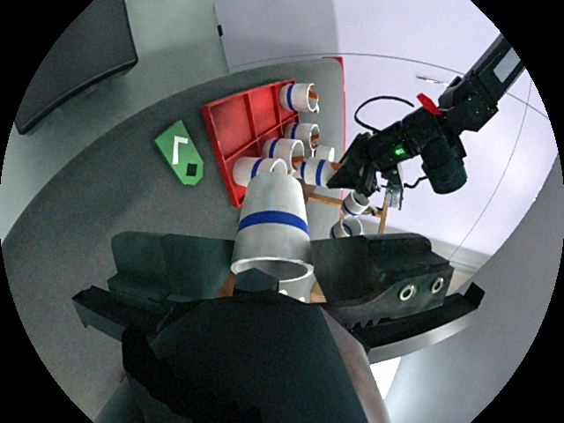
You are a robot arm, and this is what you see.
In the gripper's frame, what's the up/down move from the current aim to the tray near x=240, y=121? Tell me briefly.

13.2 cm up in the wrist view.

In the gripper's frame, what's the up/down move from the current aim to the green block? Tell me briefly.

8.3 cm up in the wrist view.

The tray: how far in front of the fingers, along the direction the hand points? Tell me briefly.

Looks like 14.9 cm.

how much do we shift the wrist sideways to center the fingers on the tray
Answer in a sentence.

It's 5.4 cm to the left.

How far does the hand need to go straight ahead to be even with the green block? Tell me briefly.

Still 6.6 cm.

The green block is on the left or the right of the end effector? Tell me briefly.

Going by the photo, left.

